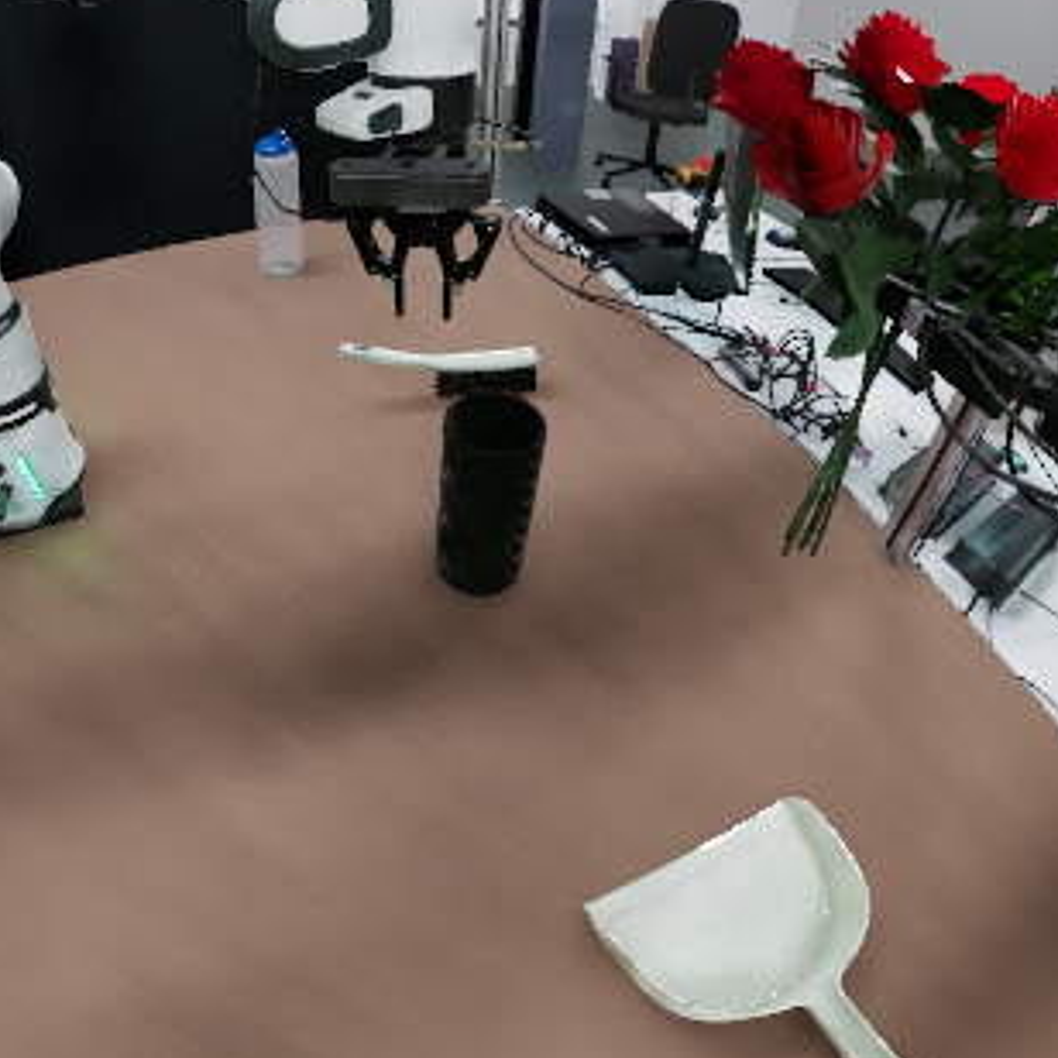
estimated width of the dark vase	9.0 cm
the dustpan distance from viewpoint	54.2 cm
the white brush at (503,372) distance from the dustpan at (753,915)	74.5 cm
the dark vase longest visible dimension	21.1 cm
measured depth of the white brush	104.2 cm
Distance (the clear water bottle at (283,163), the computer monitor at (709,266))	83.8 cm
